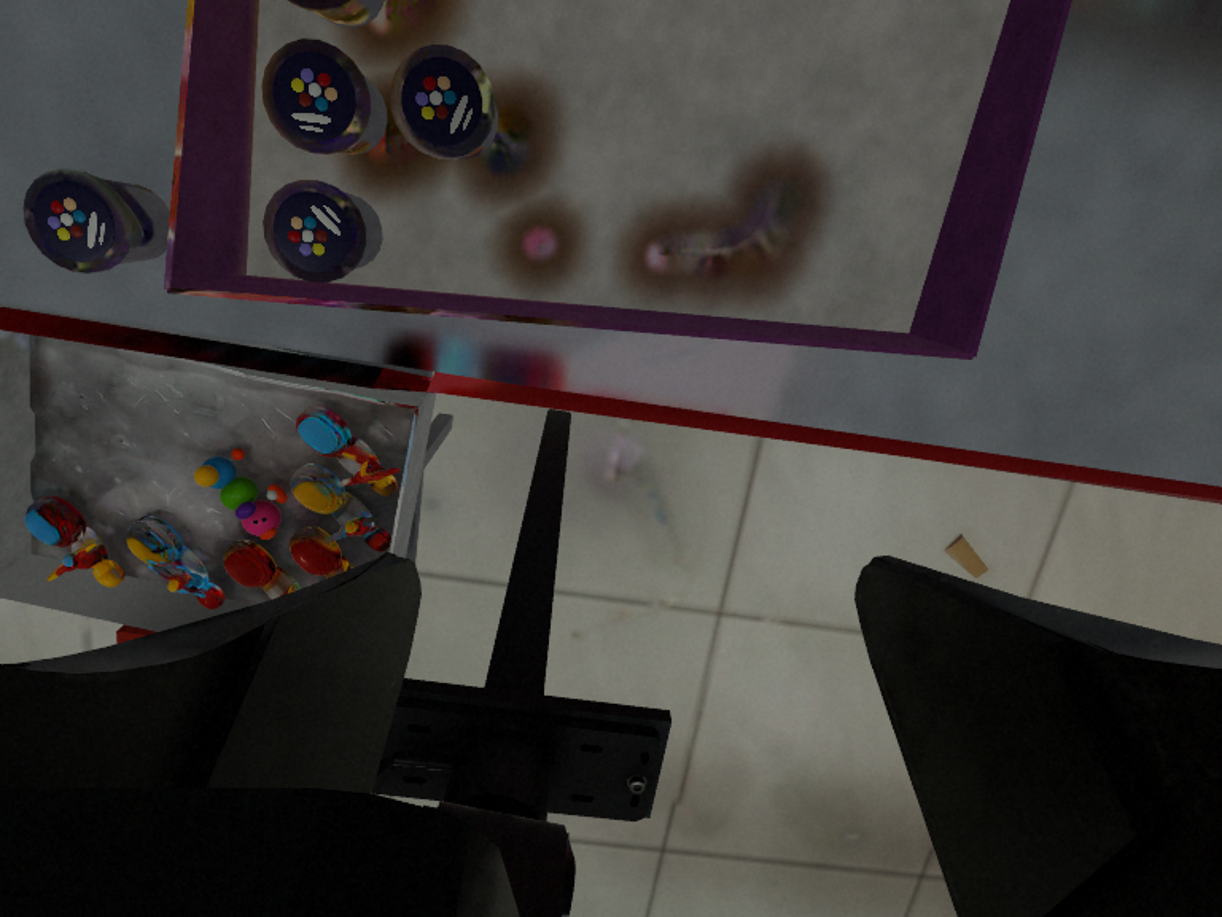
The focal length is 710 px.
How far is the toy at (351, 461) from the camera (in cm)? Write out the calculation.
Actual size ≈ 10.1 cm
Edges: (300, 414), (388, 495)
Size in the image = √((388 - 300)² + (495 - 414)²) = 120 px
Distance from the camera = focal length × actual size / size in the image = 710 × 10.1 / 120 = 59.8 cm
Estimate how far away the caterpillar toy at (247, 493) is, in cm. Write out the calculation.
Actual size ≈ 8.1 cm
Edges: (211, 457), (279, 525)
Size in the image = √((279 - 211)² + (525 - 457)²) = 96 px
Distance from the camera = focal length × actual size / size in the image = 710 × 8.1 / 96 = 59.9 cm
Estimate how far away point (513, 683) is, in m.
0.506
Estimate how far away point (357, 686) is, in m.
0.110
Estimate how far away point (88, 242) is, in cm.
34.5
